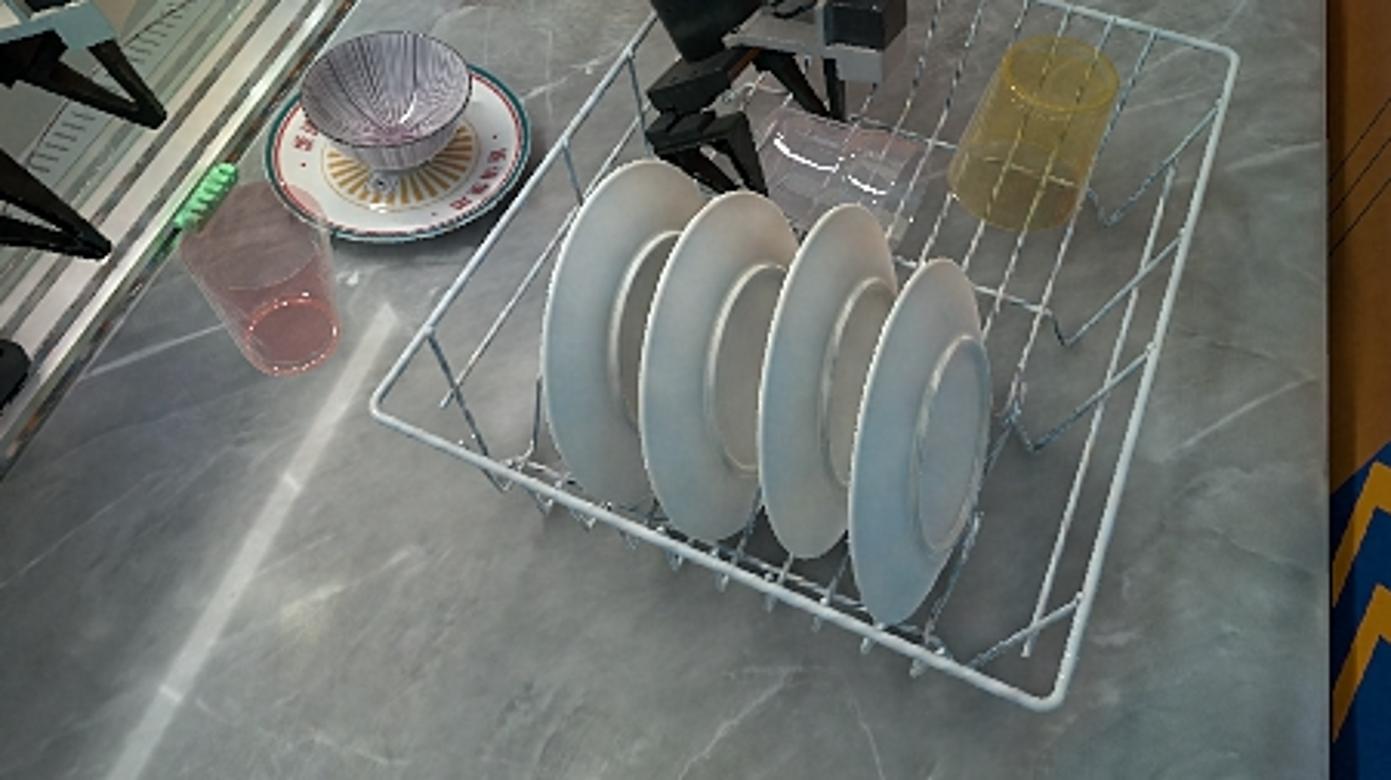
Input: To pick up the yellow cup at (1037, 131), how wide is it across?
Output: 7.6 cm
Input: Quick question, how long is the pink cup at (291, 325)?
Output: 11.3 cm
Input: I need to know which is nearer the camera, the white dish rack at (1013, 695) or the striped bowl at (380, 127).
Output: the white dish rack
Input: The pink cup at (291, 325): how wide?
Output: 7.6 cm
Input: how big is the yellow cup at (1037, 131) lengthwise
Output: 11.6 cm
